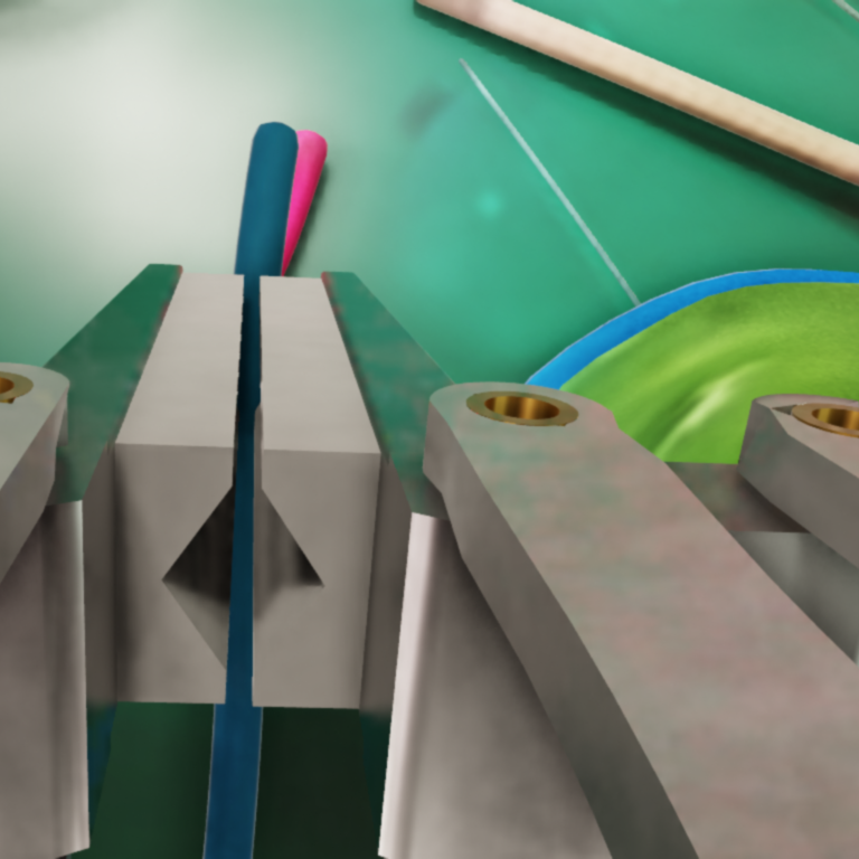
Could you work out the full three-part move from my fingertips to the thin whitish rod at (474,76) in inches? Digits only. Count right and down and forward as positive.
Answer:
[1.7, -1.3, 3.0]
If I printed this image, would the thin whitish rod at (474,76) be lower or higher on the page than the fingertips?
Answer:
higher
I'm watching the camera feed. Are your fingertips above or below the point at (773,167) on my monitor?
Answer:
below
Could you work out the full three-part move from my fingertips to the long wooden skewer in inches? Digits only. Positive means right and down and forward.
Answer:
[2.7, -1.4, 2.8]
